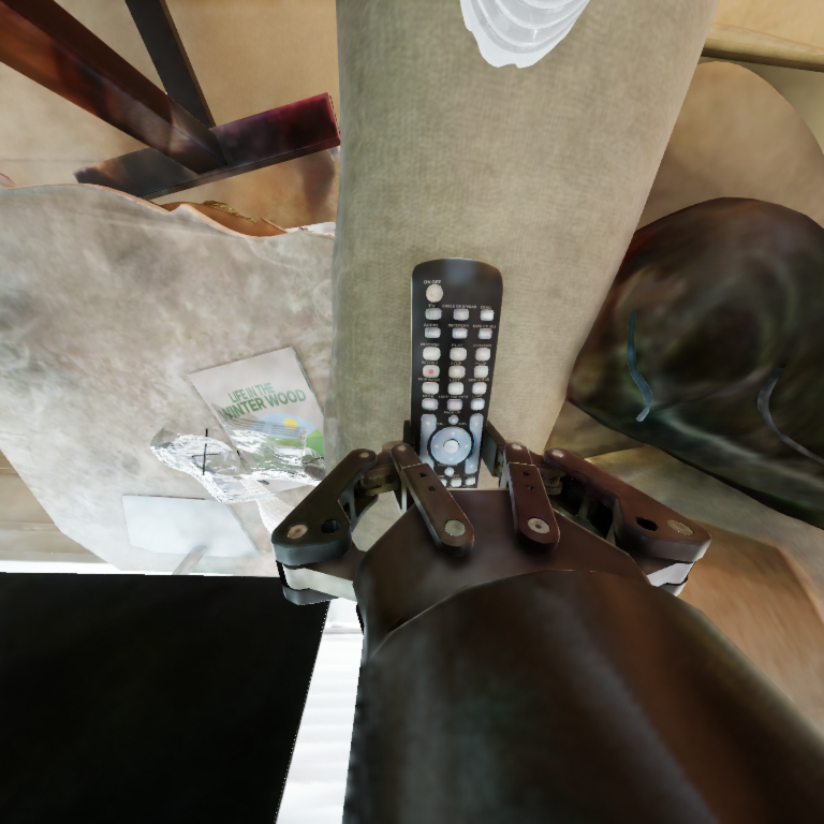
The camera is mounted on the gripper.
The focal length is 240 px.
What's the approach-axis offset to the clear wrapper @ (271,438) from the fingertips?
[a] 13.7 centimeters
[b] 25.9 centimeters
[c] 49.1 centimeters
a
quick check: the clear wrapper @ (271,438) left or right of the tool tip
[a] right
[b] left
b
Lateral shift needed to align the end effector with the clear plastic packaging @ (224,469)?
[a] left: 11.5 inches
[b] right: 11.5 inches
a
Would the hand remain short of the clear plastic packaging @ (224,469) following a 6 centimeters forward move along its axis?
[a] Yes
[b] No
a
